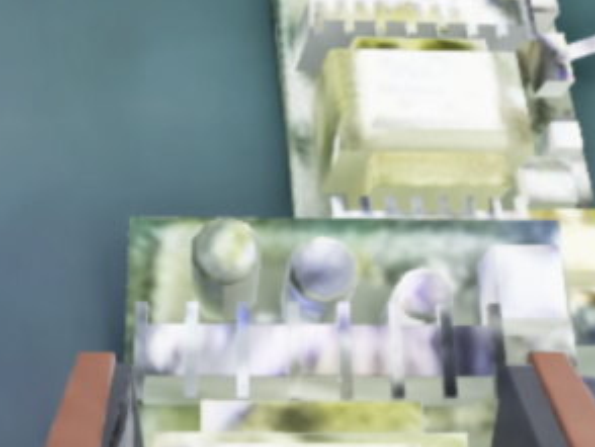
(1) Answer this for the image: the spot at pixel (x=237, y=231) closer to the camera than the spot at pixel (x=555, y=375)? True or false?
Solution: False
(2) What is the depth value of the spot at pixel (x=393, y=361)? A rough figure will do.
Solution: About 13 cm from the camera.
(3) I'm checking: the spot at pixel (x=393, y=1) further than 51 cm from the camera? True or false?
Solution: False
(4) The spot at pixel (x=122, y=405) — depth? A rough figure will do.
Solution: Maybe 11 cm.
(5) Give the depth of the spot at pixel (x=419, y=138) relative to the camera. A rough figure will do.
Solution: Estimated at 20 cm.
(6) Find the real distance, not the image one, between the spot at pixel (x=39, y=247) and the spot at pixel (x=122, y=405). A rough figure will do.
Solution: Roughly 11 cm.
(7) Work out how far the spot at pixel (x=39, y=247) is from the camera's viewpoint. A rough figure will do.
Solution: I'd say 21 cm.
